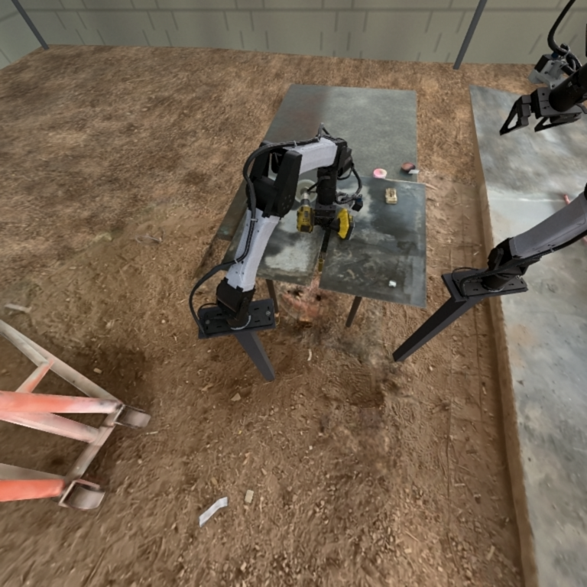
depth from camera for the spot at x=264, y=257
Measure in inches. 34.1
Could you estimate how far the spot at x=289, y=175 is from the camera (inches)? 19.6
When you look at this picture and think about how far things are from the camera, which would you say is nearer, the orange stand at x=35, y=485 or the spot at x=89, y=483? orange stand at x=35, y=485
Let me check the distance from the spot at x=89, y=483 to the spot at x=289, y=175. Measure in inches. 61.3
What is the distance between the camera and the spot at x=97, y=497 (inches)? 43.1
